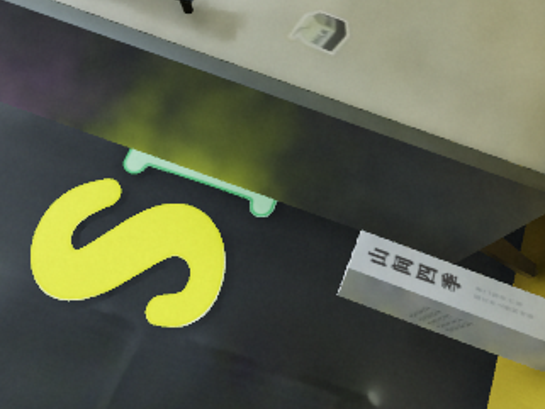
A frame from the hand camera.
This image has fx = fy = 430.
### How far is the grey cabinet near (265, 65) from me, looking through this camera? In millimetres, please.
357

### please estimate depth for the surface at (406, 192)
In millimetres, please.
413

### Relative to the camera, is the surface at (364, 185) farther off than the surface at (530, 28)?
yes

